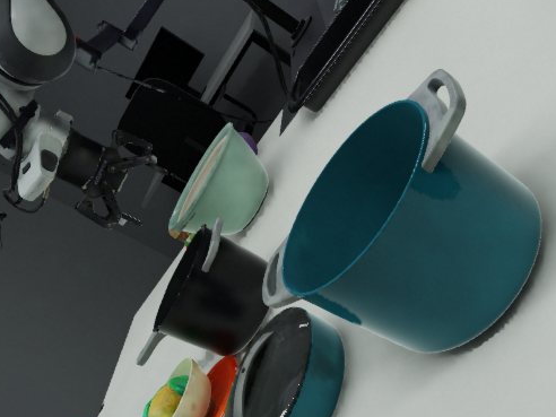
**If I drew a straight line from the mint green bowl at (234, 167) to the teal frying pan at (322, 355), how long would it be in m? Roughly is fine.**
Around 0.39 m, point to point.

**Compute the depth of the mint green bowl at (234, 167) in camera coordinates. Report lengths in m. Roughly is fine.**
0.70 m from the camera.

**Seen from the camera, which is farther off, the pan lid at (269, 387) or the teal pot at (409, 250)?**
The farther one is the pan lid.

**How far off is the black pot at (215, 281) from whoever took this picture in m? Roughly is fine.**
I'd say 0.50 m.

**Give an estimate of the distance between the black pot at (215, 281) and the point at (49, 163). Report lengths in m. Roughly is fine.**
0.37 m or so.

